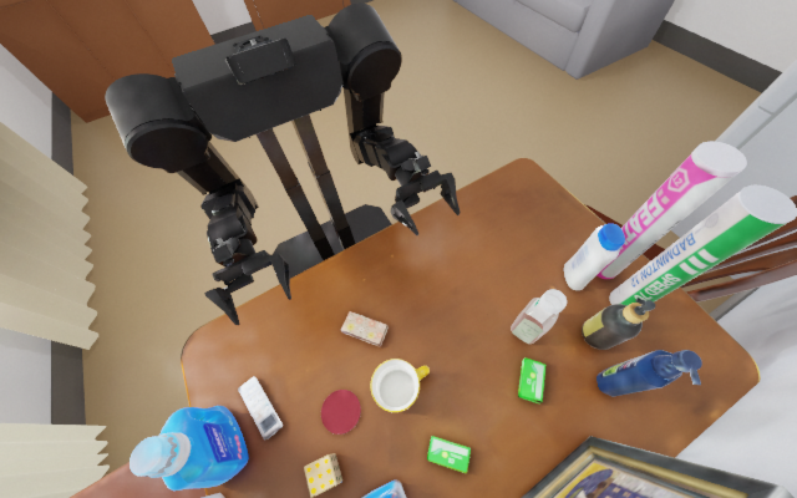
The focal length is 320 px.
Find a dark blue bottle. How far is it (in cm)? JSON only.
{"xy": [622, 379], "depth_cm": 61.9}
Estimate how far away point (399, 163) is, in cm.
69.4
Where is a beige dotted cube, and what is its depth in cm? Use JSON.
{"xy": [320, 471], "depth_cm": 61.5}
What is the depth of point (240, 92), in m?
0.539
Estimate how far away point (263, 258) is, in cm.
60.0
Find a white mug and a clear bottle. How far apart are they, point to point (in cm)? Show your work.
White mug: pixel (395, 389), depth ≈ 72.6 cm
Clear bottle: pixel (533, 329), depth ≈ 68.3 cm
Offset in the image plane ≈ 33.2 cm
Depth offset = 72.6 − 68.3 = 4.3 cm
Straight-line distance = √(offset in the image plane² + depth offset²) = √(33.2² + 4.3²) = 33.5 cm
